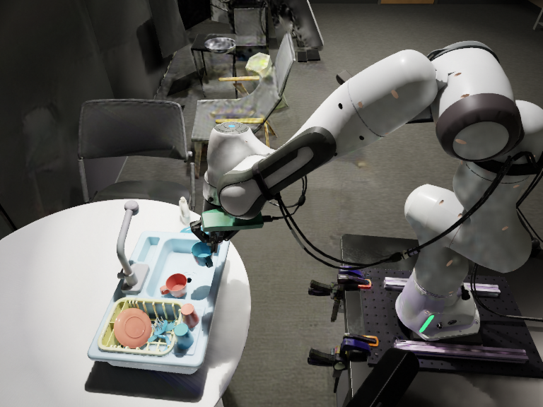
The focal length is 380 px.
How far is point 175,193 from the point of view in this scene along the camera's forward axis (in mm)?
1831

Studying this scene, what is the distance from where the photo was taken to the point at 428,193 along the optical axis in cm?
81.2

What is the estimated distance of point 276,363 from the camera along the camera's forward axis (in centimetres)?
200.2

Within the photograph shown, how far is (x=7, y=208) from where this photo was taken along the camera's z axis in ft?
5.872

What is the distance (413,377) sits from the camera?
0.439m

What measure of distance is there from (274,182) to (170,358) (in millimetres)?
493

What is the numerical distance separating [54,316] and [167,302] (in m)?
0.352

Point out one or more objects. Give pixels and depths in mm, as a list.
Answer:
- yellow dish rack [107, 337]: 910 mm
- lounge chair [252, 121]: 2680 mm
- grey chair [124, 136]: 1719 mm
- orange plate [125, 326]: 914 mm
- blue cup [206, 258]: 949 mm
- grey toy faucet [135, 284]: 979 mm

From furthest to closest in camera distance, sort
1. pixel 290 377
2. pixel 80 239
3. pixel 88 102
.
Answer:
pixel 290 377 → pixel 88 102 → pixel 80 239

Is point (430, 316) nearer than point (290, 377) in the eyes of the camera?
Yes

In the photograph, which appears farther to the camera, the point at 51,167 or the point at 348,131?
the point at 51,167

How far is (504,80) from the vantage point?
528 millimetres

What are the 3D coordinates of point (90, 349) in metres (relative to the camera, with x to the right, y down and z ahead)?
(-0.417, 0.336, 0.872)

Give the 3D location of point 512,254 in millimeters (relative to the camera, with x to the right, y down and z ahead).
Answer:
(457, 97, 720)

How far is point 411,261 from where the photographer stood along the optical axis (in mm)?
1229

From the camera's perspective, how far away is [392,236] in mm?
2662

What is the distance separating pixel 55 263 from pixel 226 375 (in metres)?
0.654

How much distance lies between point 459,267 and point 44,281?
1132 millimetres
